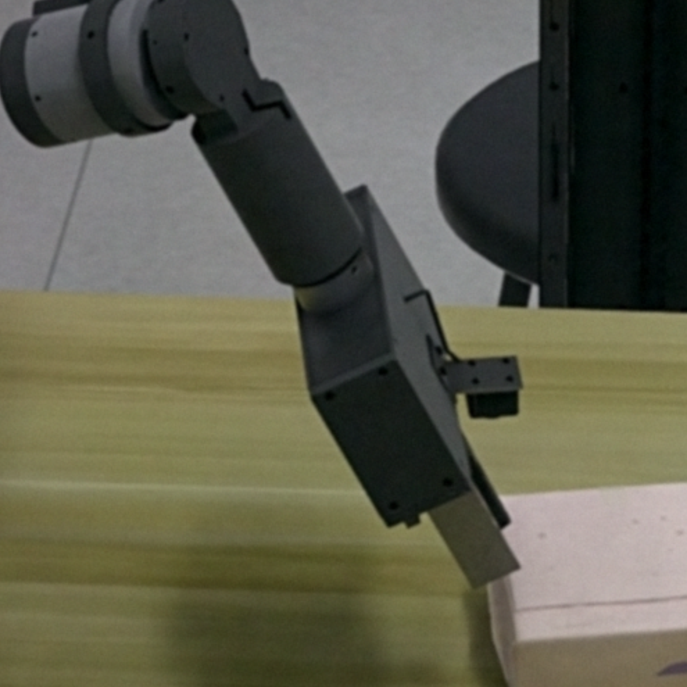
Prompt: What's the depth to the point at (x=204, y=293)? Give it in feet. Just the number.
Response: 13.1

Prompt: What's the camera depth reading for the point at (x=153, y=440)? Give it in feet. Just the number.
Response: 8.1

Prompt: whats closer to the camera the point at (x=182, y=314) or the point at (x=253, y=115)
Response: point at (x=253, y=115)

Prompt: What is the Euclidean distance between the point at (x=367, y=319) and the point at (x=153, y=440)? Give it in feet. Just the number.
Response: 1.2

